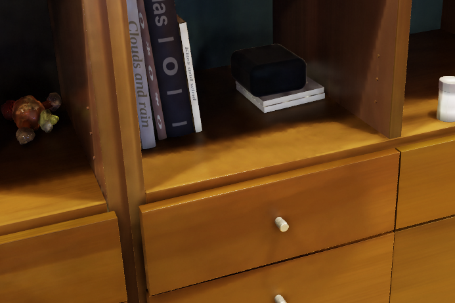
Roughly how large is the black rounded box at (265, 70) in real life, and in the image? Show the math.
Real span ≈ 11.9 cm
Endpoints: (231, 76), (306, 63)
Span in the image = √((306 - 231)² + (76 - 63)²) = 76 px
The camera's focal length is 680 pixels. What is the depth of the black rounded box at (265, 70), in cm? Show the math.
Depth = focal length · real span / span in the image = 680 · 11.9 / 76 = 106.5 cm
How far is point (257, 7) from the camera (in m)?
1.151
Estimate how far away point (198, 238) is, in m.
0.823
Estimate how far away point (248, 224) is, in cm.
84.0
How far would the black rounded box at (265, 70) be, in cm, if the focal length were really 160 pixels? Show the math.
Depth = focal length · real span / span in the image = 160 · 11.9 / 76 = 25.1 cm
